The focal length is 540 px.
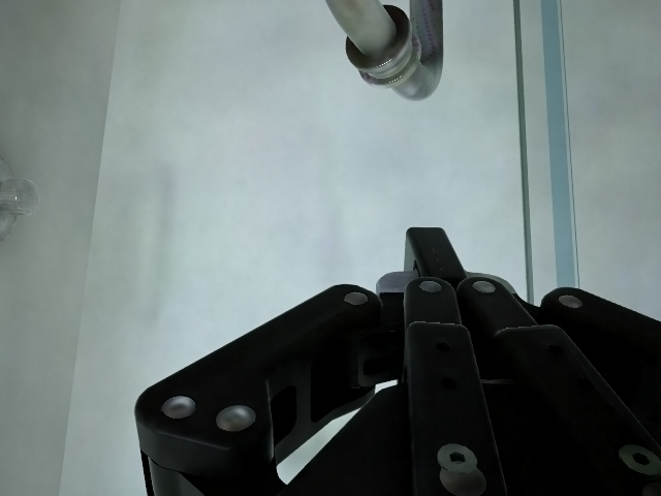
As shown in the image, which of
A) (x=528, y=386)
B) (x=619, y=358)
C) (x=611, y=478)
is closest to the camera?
(x=611, y=478)

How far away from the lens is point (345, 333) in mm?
114

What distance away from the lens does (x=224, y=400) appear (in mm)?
90

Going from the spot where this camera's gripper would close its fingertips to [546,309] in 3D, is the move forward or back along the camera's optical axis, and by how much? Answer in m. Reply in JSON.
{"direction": "back", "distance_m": 0.052}

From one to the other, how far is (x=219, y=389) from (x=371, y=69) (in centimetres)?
18.1

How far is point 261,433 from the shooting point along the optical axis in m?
0.083

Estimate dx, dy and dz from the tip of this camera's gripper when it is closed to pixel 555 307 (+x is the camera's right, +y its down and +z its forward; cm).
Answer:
(2.1, 1.1, -5.3)

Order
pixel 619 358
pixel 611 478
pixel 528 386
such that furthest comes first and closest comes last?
pixel 619 358
pixel 528 386
pixel 611 478

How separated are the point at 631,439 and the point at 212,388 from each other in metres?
0.066

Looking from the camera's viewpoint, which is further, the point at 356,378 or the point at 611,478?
the point at 356,378

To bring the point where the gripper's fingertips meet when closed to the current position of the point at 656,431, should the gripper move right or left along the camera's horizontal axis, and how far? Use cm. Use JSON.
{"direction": "right", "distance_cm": 2.4}

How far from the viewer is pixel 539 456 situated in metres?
0.082

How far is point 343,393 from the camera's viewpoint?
126mm

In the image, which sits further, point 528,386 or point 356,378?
point 356,378

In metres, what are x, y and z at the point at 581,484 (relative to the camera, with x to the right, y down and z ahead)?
(0.036, 0.034, 0.077)

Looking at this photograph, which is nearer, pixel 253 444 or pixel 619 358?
pixel 253 444

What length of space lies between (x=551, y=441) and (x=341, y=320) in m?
0.046

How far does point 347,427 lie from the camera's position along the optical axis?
8.8 cm

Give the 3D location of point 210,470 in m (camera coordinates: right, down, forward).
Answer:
(-0.019, 0.035, 0.084)

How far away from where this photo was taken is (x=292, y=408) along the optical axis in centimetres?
11.0

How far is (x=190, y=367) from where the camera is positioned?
9.6 cm

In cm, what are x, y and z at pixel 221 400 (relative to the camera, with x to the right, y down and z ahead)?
(-1.8, 2.5, 8.9)

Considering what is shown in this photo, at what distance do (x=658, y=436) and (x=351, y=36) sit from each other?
0.187m

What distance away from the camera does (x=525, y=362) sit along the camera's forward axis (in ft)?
0.310

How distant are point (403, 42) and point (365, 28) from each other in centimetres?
2.1

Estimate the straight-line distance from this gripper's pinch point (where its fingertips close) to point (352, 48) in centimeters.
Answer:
11.7

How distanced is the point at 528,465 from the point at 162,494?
59mm
